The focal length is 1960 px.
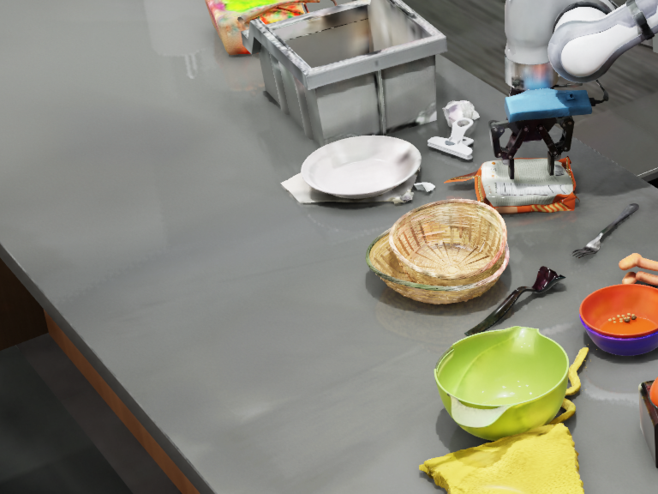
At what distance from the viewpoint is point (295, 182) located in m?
3.433

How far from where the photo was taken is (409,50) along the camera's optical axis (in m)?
3.459

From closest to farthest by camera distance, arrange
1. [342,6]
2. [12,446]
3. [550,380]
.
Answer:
[550,380] < [342,6] < [12,446]

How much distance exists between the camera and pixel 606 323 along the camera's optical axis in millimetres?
2916

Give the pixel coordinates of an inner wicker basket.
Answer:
(463, 269)

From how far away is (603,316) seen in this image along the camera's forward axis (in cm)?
292.2

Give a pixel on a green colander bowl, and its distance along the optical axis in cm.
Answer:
[494, 373], 280.5 cm

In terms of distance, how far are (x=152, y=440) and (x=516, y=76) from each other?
1.500m

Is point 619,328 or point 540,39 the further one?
point 540,39

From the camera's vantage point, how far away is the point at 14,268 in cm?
334.4

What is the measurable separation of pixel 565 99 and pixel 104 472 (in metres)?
1.655

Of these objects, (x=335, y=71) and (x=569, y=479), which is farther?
(x=335, y=71)

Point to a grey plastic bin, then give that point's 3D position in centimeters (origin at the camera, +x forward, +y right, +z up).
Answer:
(362,92), at (348.6, 6.0, 27.5)

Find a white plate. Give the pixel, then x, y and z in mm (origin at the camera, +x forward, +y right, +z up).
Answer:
[323,168], at (3432, -10, 137)

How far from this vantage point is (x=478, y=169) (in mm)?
3331

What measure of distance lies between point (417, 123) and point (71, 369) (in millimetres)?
1473

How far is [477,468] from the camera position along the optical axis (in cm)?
263.4

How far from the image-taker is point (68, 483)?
4.305 meters

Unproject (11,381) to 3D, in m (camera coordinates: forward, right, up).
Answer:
(4.688, -0.760, -0.321)

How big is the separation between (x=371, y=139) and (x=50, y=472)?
1314 mm

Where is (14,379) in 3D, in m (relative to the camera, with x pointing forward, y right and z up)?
(4.694, -0.754, -0.317)
